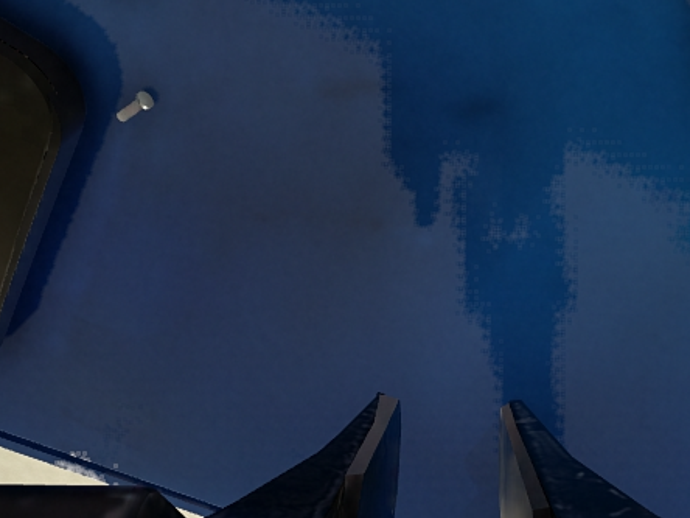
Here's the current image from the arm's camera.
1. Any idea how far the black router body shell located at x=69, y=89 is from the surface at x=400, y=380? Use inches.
4
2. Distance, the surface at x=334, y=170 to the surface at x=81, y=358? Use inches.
4
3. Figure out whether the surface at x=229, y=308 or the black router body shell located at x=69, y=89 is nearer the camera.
black router body shell located at x=69, y=89
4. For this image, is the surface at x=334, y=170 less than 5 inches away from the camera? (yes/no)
no
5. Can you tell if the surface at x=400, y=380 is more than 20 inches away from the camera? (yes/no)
no
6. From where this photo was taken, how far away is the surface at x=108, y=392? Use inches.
9
